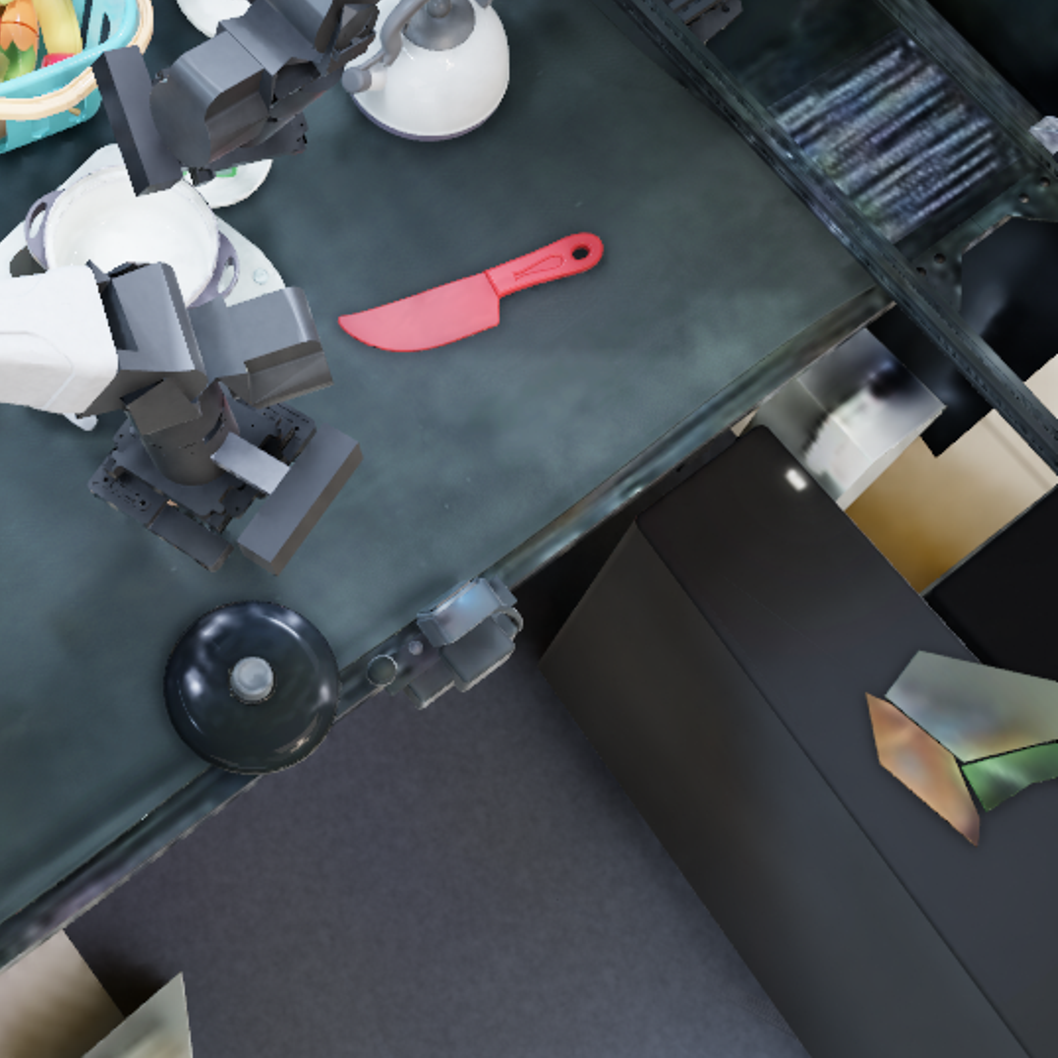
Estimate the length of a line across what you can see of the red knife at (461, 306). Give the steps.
Real size ≈ 18.9 cm
Endpoints: (361, 342), (601, 257)
Size in the image = √((601 − 361)² + (342 − 257)²) = 255 px
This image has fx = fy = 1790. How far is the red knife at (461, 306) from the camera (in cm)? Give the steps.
Distance from the camera = focal length × real size ÷ size in the image = 1790 × 18.9 ÷ 255 = 132.7 cm
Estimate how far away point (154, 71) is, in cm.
135.3
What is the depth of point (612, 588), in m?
1.653
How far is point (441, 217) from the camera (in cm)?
132.2
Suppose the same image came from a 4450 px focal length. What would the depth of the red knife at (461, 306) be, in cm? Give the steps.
Distance from the camera = focal length × real size ÷ size in the image = 4450 × 18.9 ÷ 255 = 329.8 cm
